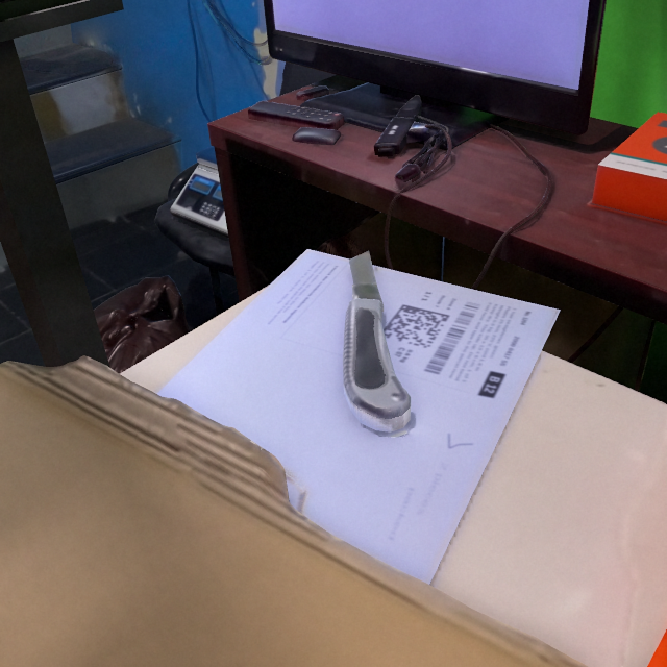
Please compare pixel x=381, y=448 and the dark rounded rectangular block located at x=310, y=138 and say which is nearer to the camera. Format: JSON
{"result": "pixel x=381, y=448"}

Please compare pixel x=374, y=123 and the dark cable located at x=501, y=239 and say which is nearer to the camera. Format: JSON
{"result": "dark cable located at x=501, y=239"}

Please compare the black tv stick located at x=398, y=139 and the utility knife located at x=367, y=403 and say which is nearer to the camera. Format: JSON
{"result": "utility knife"}

Please compare the black remote control located at x=266, y=113 and pixel x=104, y=344 and say which is nearer to the camera. Format: JSON
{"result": "black remote control located at x=266, y=113"}

